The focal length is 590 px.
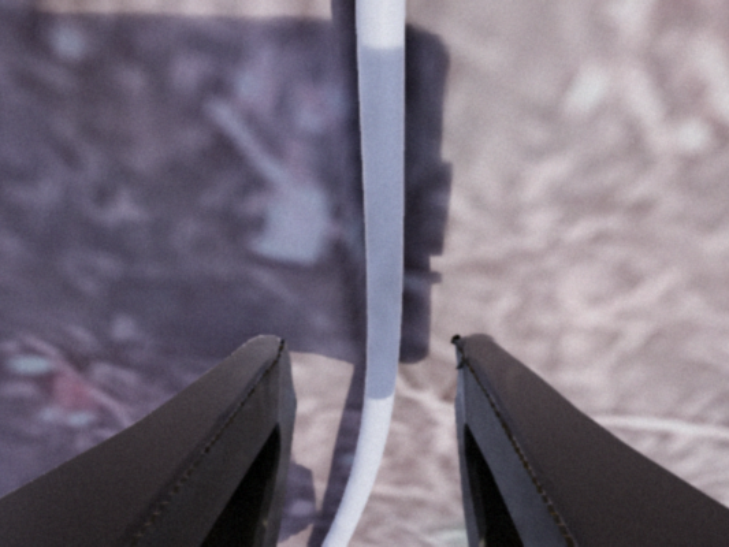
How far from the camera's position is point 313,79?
89mm

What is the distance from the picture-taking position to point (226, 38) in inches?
3.42

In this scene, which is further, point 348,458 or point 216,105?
point 348,458

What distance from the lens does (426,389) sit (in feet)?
0.405

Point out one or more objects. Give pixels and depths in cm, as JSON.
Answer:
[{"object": "white tube", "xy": [378, 197], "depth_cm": 8.5}]

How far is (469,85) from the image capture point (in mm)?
88

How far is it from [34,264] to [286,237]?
4.8 centimetres

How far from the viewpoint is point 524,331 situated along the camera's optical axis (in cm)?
11.7

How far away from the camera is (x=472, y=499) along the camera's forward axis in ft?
0.242

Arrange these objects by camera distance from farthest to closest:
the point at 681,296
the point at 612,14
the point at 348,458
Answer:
the point at 348,458
the point at 681,296
the point at 612,14

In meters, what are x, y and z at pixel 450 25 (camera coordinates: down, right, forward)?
(-0.035, 0.012, 0.083)

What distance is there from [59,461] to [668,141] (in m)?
0.152

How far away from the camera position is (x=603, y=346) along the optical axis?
0.117m

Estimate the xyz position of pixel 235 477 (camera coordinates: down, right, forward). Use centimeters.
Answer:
(2.0, -1.3, 5.8)

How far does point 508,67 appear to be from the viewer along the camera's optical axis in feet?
0.282

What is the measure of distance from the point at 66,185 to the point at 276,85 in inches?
1.71

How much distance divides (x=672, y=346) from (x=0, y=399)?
14.5cm

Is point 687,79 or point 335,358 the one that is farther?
point 335,358
